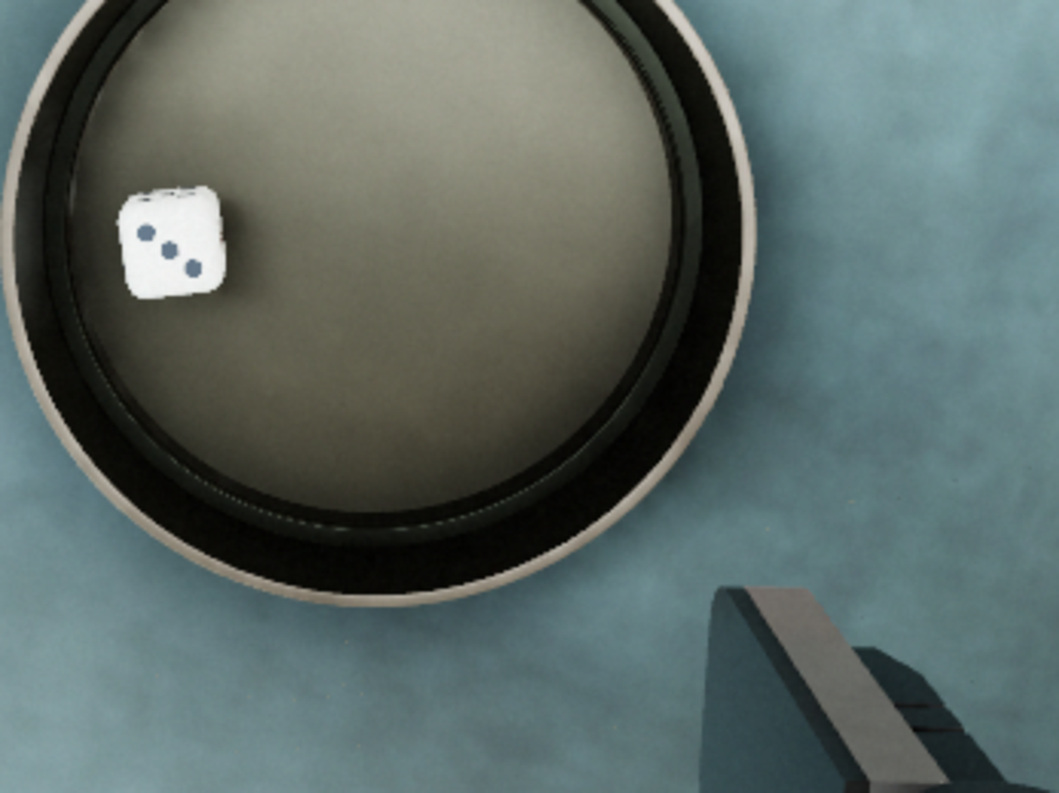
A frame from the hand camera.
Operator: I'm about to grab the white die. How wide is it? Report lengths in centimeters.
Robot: 1.1 cm
